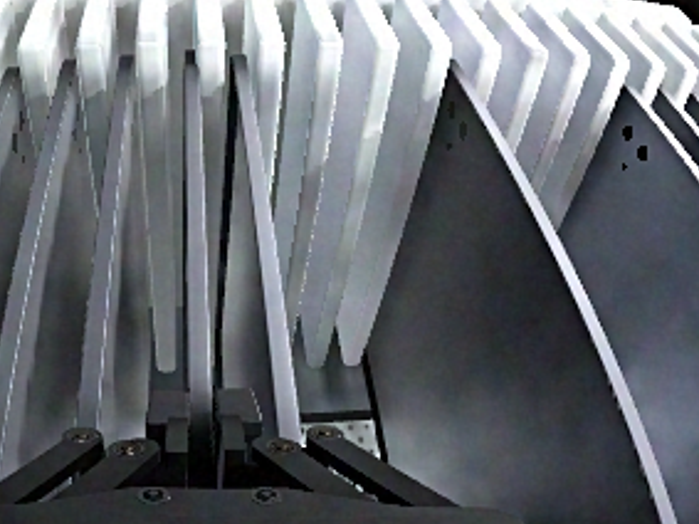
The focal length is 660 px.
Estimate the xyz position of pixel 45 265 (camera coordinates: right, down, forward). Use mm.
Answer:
(-88, 2, 179)

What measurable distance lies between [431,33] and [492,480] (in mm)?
174

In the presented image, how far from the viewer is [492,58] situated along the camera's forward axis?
0.846 feet

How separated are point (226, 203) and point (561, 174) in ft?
0.557

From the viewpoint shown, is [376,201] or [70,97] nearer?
[70,97]

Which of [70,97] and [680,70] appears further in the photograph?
[680,70]

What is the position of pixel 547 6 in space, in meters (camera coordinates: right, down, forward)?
(0.102, -0.121, 0.301)

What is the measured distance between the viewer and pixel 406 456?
33.7 cm

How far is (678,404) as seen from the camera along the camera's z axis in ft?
0.859

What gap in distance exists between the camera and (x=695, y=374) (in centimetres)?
25.3

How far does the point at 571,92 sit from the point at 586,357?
0.454ft

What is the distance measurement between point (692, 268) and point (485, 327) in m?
0.095

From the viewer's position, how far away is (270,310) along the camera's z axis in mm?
167

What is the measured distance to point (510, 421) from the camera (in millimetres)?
233

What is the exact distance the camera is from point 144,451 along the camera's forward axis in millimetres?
108

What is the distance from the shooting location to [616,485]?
169 millimetres

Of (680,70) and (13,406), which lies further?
(680,70)

